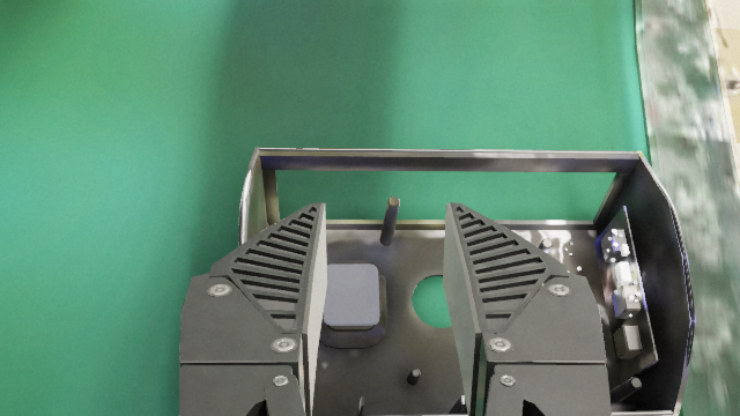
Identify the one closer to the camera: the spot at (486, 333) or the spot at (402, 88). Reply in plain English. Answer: For the spot at (486, 333) versus the spot at (402, 88), closer to the camera is the spot at (486, 333).
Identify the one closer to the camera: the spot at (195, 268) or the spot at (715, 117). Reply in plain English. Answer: For the spot at (195, 268) versus the spot at (715, 117), closer to the camera is the spot at (195, 268).
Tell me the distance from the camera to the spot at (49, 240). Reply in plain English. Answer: The estimated depth of the spot at (49, 240) from the camera is 39 centimetres.
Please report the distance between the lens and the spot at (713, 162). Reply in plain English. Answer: Seen from the camera, the spot at (713, 162) lies at a depth of 43 centimetres.
